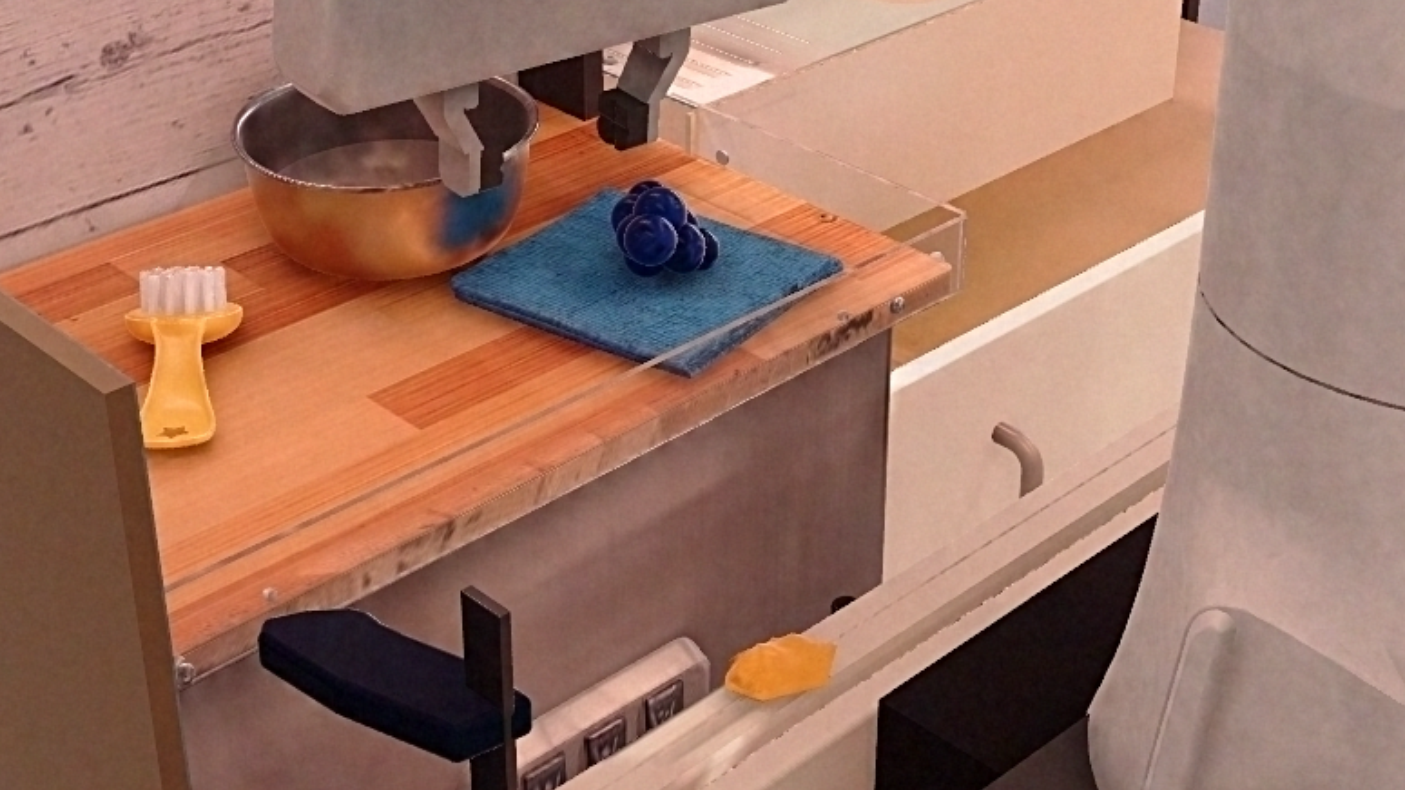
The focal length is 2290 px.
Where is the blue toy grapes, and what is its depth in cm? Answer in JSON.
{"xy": [655, 240], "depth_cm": 81.6}
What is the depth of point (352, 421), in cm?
76.4
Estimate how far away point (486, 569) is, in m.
0.76
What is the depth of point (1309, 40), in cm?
46.6
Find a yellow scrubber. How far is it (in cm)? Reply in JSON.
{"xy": [169, 298], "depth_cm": 78.8}
